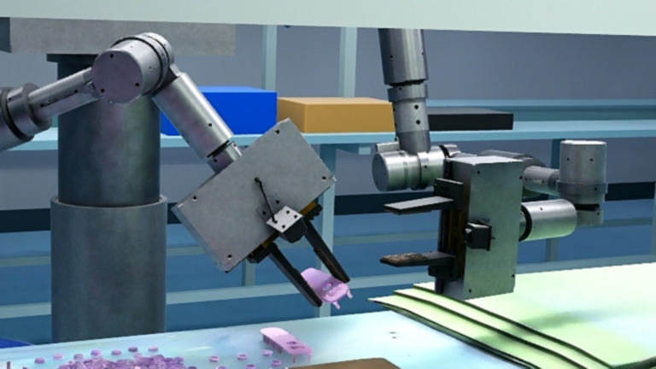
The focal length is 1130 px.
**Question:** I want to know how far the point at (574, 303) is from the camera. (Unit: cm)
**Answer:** 140 cm

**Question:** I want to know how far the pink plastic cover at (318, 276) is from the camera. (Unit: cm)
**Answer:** 122 cm

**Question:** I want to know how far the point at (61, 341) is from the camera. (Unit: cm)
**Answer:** 151 cm

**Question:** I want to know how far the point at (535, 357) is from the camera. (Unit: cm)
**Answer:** 121 cm

